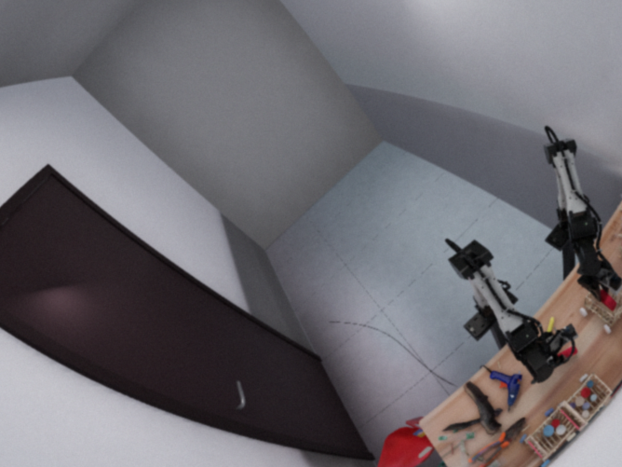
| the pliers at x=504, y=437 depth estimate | 76.2cm |
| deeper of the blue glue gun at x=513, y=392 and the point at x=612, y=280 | The blue glue gun at x=513, y=392 |
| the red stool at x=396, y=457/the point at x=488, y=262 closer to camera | The point at x=488, y=262 |
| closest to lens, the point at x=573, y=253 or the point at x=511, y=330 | The point at x=511, y=330 |
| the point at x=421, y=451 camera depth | 113.9cm |
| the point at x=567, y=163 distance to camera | 71.8cm |
